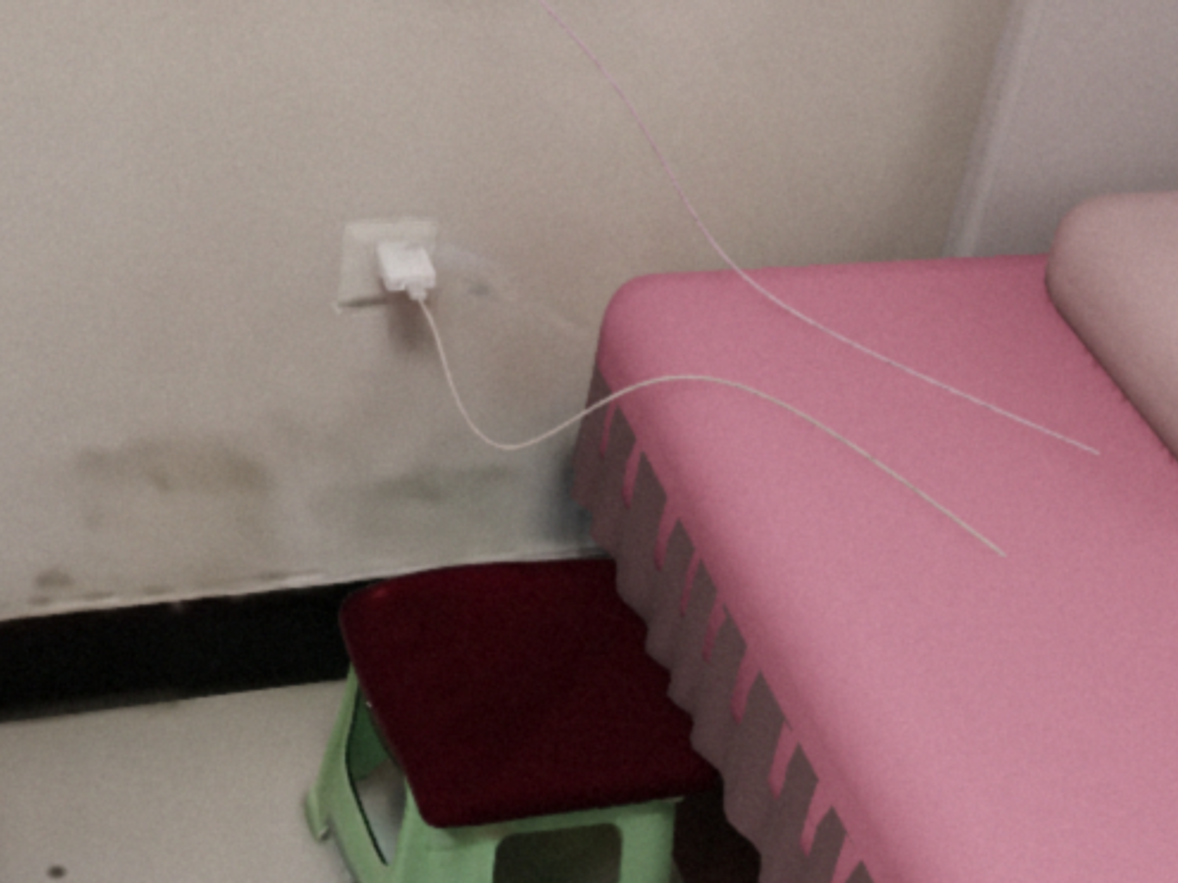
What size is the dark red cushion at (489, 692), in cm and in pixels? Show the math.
Actual span ≈ 26.1 cm
Endpoints: (371, 709), (665, 667)
Span in pixels = √((665 − 371)² + (709 − 667)²) = 297 px
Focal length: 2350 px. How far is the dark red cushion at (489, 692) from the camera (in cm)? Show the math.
Distance from the camera = focal length × actual span / span in pixels = 2350 × 26.1 / 297 = 206.5 cm
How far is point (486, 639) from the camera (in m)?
2.044
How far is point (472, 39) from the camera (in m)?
1.977
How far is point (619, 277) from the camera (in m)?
2.193
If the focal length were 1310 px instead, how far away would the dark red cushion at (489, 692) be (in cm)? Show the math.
Distance from the camera = focal length × actual span / span in pixels = 1310 × 26.1 / 297 = 115.1 cm
